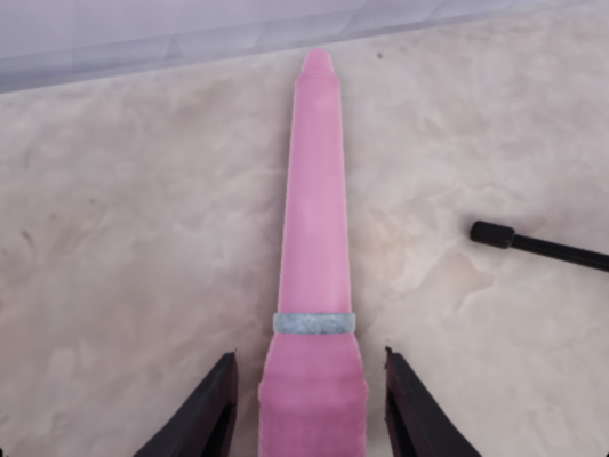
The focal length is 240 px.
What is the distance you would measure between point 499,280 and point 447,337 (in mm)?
45

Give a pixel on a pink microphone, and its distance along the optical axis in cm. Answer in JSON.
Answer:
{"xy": [333, 395], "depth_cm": 8.2}

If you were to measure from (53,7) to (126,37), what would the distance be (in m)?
0.04

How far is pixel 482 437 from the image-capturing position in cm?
10.8

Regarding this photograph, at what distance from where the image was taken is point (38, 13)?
0.18 meters

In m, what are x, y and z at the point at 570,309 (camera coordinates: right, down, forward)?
(0.146, 0.044, 0.120)

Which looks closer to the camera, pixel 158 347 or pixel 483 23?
pixel 158 347

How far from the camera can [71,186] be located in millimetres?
165

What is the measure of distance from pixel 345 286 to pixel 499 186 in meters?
0.12

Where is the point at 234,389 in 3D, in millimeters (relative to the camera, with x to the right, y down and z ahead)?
(-28, 66, 101)

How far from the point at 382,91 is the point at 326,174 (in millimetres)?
101

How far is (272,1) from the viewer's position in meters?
0.19

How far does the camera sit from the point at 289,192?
0.400 ft

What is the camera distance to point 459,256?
0.435ft

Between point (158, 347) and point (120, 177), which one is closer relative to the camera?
point (158, 347)

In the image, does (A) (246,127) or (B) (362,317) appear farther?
(A) (246,127)

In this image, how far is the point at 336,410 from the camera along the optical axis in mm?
80

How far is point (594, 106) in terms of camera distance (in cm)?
15.4
